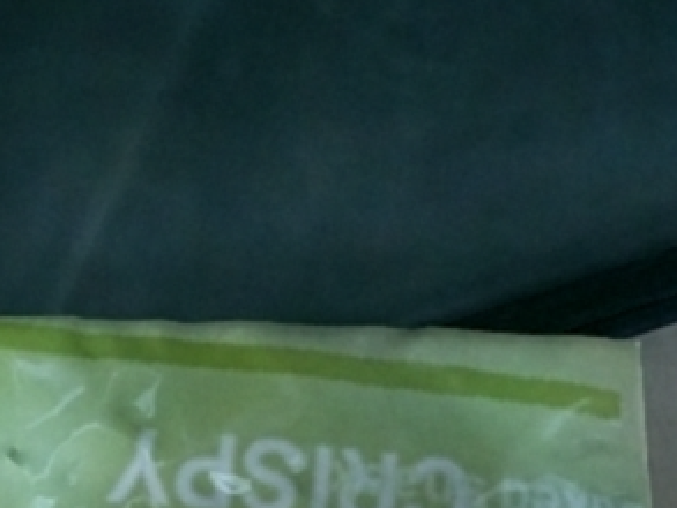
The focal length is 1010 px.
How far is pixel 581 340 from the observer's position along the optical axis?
14.1 centimetres

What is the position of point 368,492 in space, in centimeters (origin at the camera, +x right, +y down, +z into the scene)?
(0.4, 3.0, 12.4)

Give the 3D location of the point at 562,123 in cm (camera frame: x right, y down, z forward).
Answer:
(4.3, -2.5, 19.9)

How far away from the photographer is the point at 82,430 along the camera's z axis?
0.128 m

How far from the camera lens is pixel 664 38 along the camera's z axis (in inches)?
7.87

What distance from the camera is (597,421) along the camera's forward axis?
135 mm

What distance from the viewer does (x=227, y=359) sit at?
0.435 ft

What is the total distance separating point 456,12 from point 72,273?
0.293ft

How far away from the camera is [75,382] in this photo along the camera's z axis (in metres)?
0.132

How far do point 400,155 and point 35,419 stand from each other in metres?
0.094

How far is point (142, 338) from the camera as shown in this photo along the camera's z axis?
0.136m

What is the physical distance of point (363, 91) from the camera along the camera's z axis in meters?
0.198

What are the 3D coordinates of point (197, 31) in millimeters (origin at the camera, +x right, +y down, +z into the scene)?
(-27, -43, 197)

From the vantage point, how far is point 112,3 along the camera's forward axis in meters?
0.196
